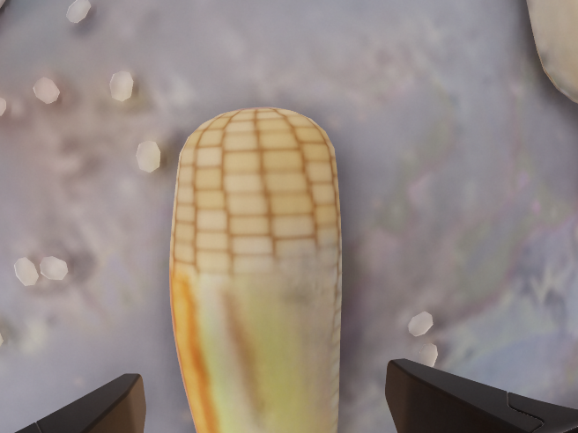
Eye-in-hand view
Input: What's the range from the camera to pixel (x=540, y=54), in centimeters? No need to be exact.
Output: approx. 14 cm
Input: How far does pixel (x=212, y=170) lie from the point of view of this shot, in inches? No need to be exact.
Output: approx. 4 in
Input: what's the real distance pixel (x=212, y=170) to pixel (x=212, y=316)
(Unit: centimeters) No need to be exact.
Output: approx. 3 cm
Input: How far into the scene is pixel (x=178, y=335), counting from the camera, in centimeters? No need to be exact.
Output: approx. 11 cm
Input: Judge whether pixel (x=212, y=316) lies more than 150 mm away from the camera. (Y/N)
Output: N
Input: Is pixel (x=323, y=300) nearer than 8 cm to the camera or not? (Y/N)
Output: N
